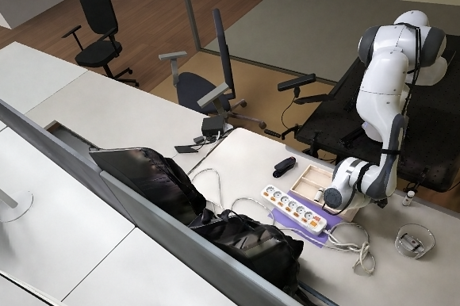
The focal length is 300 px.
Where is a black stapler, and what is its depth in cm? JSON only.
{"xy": [289, 166], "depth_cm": 144.8}
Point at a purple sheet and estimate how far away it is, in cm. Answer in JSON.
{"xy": [285, 221], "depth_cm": 129.4}
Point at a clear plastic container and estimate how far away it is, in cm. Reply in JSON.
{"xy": [421, 233], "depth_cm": 110.3}
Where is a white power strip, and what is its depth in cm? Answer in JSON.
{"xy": [278, 200], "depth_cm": 132.0}
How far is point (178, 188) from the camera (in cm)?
101.1
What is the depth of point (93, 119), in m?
2.095
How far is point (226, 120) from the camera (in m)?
2.648
